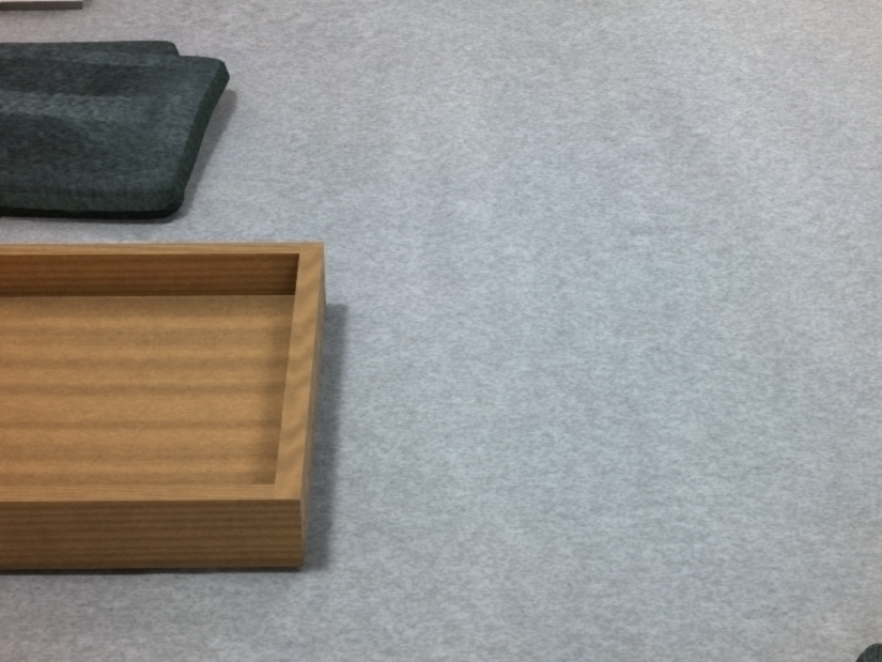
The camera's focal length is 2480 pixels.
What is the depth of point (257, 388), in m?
0.828
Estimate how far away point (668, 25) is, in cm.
111.3
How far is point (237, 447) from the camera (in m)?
0.797
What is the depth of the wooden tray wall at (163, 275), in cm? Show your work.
Actual size ~ 1.9 cm
Edges: (163, 243), (163, 296)
Size in the image = 296 - 243 = 53 px
Depth = focal length * actual size / size in the image = 2480 * 1.9 / 53 = 88.9 cm
